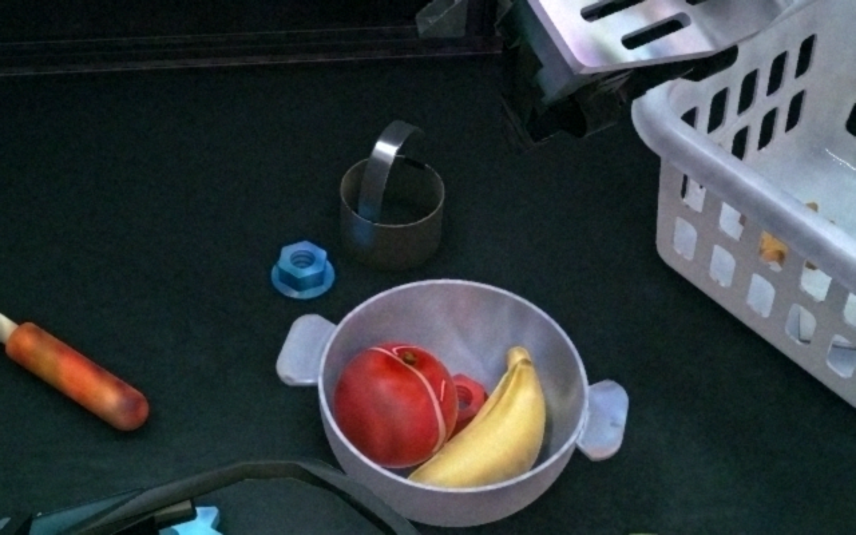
The physical width of the metallic cookie cutter seen at (416,237) comes out to 55 mm.
The width of the blue hexagonal ring seen at (288,276) is 30 mm.
From the look of it, the knife seen at (47,363) is 623 mm from the camera.
